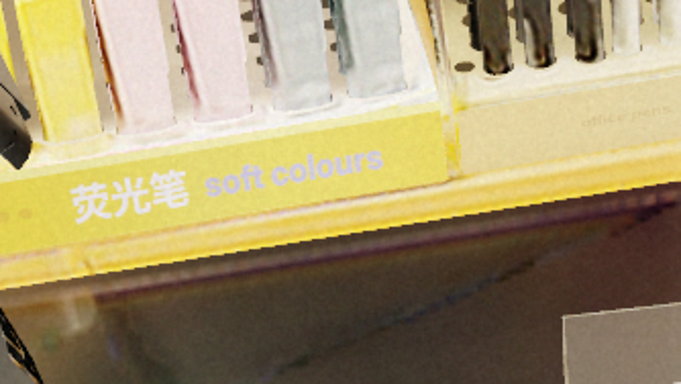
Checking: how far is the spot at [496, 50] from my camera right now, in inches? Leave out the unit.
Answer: 40.0
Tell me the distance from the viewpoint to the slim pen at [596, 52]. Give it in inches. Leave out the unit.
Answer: 40.1
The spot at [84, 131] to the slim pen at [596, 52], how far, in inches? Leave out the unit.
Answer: 7.1
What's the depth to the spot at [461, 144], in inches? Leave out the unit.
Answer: 39.9
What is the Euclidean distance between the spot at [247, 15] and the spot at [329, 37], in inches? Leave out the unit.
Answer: 1.5
